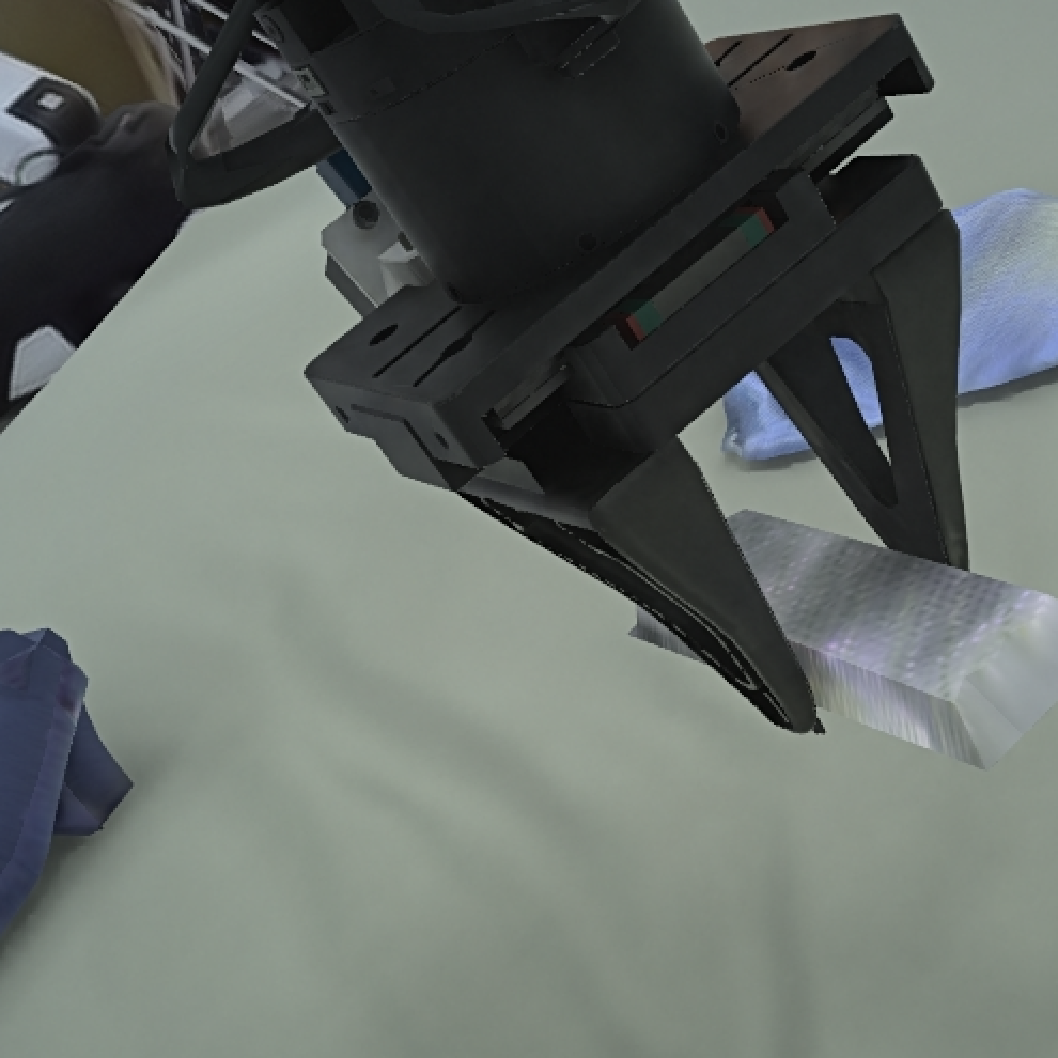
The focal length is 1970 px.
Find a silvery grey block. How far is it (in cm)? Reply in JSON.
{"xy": [990, 665], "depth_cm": 32.2}
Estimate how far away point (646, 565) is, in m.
0.31
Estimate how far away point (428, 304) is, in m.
0.33
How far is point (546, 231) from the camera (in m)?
0.30
